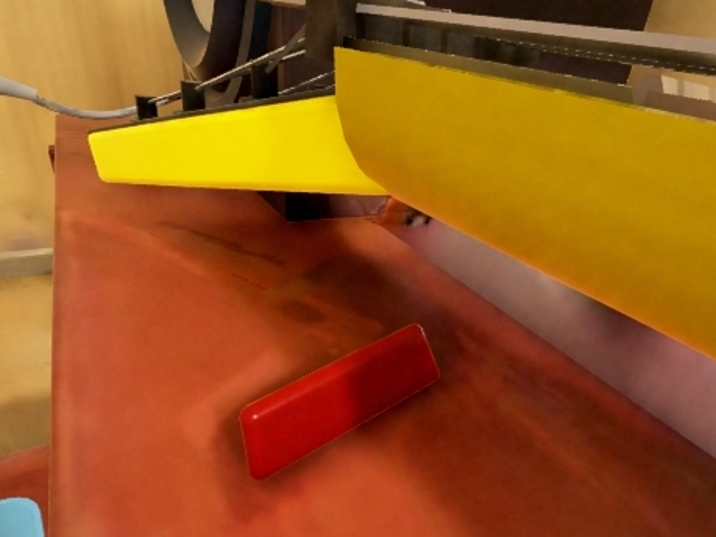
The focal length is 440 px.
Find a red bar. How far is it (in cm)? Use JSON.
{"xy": [264, 420], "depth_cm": 6.7}
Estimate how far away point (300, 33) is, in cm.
6.5
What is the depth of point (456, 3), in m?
0.172
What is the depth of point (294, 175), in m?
0.071
